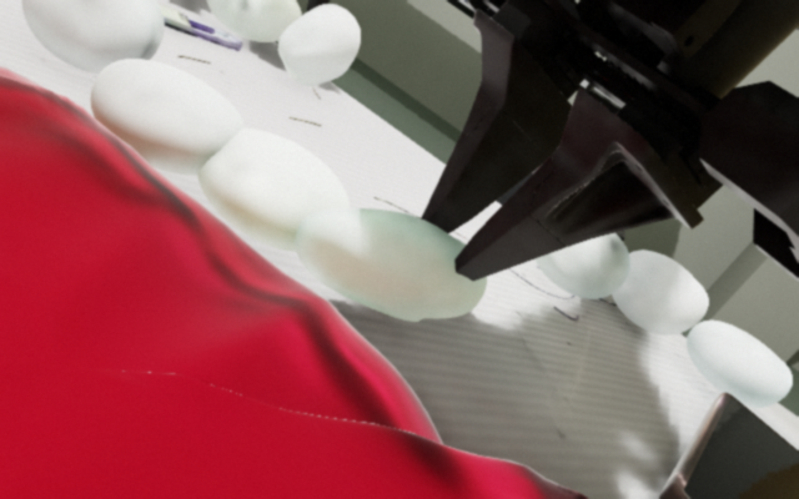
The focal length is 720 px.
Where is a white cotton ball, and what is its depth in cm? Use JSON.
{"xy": [396, 280], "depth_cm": 24.0}
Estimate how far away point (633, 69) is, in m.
0.218
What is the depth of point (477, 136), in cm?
25.3
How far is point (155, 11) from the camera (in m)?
0.312
